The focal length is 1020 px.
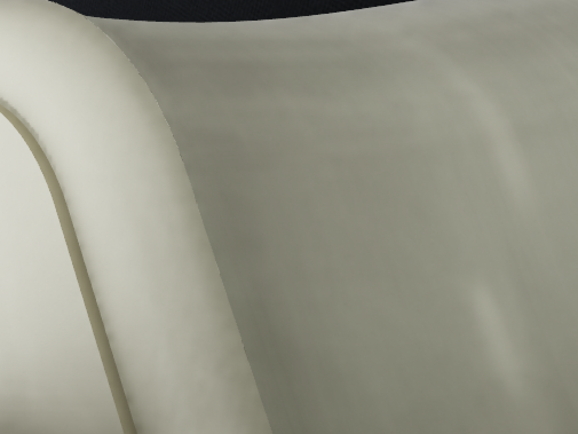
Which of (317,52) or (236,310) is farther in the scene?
(317,52)

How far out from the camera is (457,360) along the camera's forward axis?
119 millimetres

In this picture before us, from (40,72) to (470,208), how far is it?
0.06 meters

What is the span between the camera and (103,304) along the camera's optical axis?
0.10 m

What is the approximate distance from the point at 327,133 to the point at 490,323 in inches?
1.22

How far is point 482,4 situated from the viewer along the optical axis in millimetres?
168

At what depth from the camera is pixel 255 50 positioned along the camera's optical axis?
12.3 centimetres

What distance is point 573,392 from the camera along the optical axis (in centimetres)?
13.1

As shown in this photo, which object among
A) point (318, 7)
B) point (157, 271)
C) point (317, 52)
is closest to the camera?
point (157, 271)

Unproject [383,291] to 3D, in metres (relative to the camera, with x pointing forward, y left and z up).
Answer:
(0.115, -0.011, -0.008)

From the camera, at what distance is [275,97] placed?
116 millimetres

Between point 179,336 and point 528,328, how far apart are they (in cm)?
5.1

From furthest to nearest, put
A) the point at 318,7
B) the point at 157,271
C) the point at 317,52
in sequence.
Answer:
the point at 318,7, the point at 317,52, the point at 157,271

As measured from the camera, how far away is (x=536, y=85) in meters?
0.15

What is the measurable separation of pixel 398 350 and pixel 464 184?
2.7 centimetres

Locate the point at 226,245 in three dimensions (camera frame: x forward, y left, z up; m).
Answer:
(0.101, 0.006, -0.003)

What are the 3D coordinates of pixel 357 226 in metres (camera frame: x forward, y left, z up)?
(0.115, -0.008, -0.001)

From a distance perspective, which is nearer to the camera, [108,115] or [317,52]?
[108,115]

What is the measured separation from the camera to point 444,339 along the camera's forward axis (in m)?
0.12

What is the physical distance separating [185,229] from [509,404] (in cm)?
4.8

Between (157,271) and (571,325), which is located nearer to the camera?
(157,271)

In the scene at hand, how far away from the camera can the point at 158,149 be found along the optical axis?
10.0 cm
